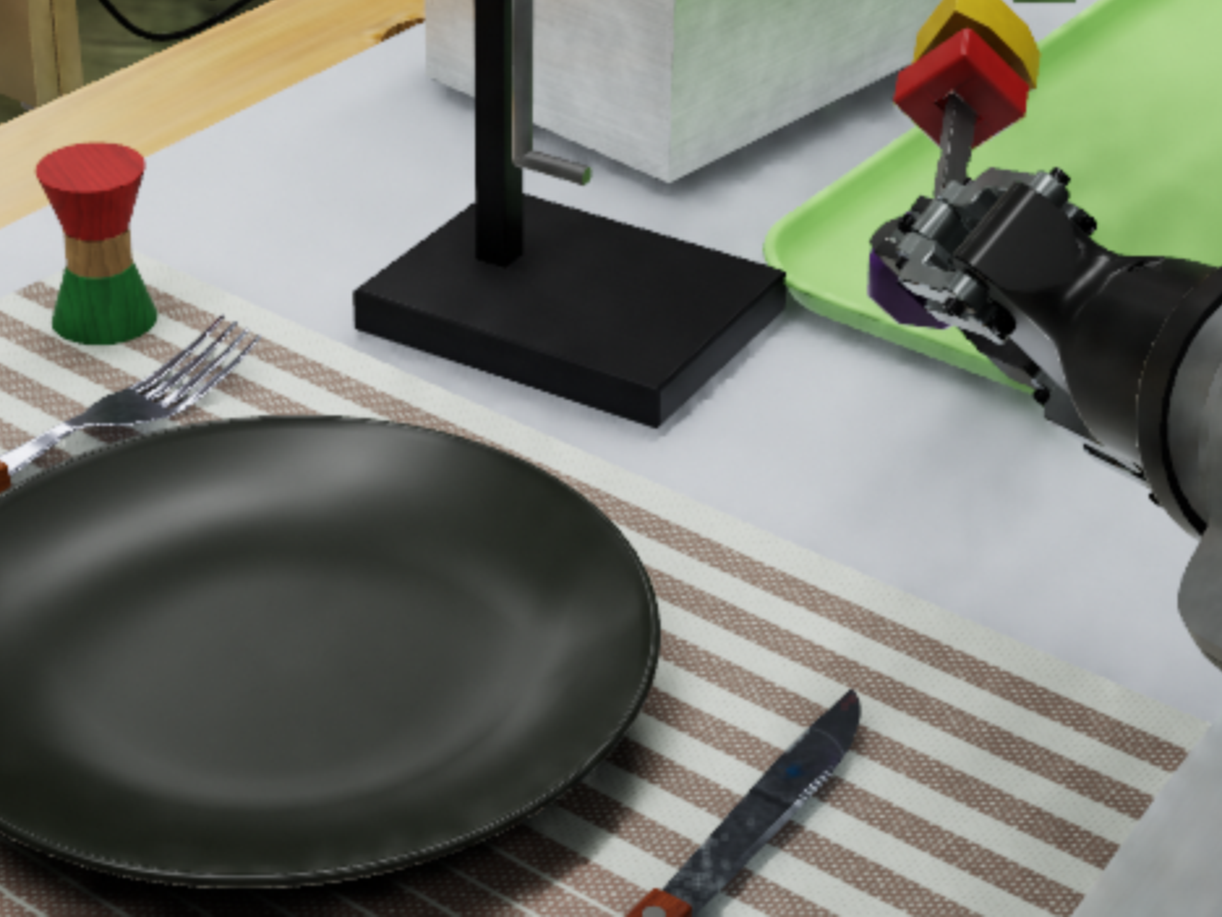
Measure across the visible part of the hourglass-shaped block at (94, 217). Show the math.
Physical span ≈ 6.7 cm
Edge pixels: (88, 143), (105, 344)
Span in the image = √((105 - 88)² + (344 - 143)²) = 202 px
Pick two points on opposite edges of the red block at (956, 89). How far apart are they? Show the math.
Physical span ≈ 3.2 cm
Edge pixels: (924, 57), (999, 132)
Span in the image = √((999 - 924)² + (132 - 57)²) = 106 px
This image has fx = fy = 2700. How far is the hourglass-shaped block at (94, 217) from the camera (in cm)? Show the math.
Distance = focal length · physical span / span in the image = 2700 · 6.7 / 202 = 89.6 cm
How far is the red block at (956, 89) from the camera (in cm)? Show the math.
Distance = focal length · physical span / span in the image = 2700 · 3.2 / 106 = 81.5 cm
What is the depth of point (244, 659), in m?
0.753
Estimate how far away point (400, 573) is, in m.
0.788
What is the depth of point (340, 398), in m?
0.880
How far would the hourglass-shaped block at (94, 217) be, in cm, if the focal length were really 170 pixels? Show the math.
Distance = focal length · physical span / span in the image = 170 · 6.7 / 202 = 5.6 cm
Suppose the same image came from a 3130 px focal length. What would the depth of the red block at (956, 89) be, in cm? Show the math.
Distance = focal length · physical span / span in the image = 3130 · 3.2 / 106 = 94.5 cm
